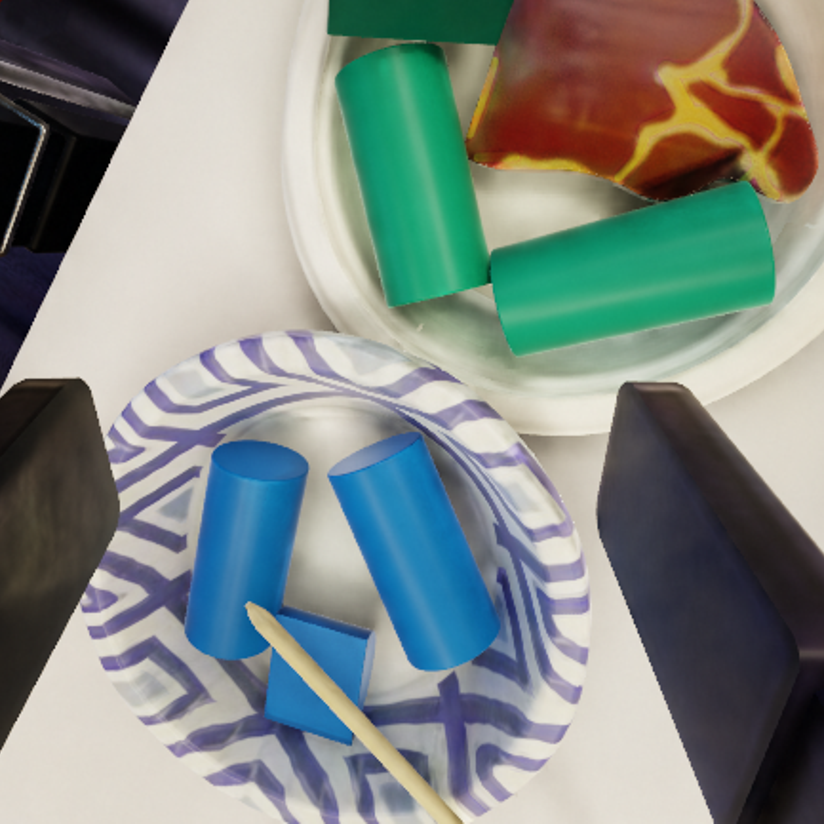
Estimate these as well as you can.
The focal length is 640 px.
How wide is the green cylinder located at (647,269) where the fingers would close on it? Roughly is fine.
0.03 metres
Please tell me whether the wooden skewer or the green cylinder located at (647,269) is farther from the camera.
The wooden skewer
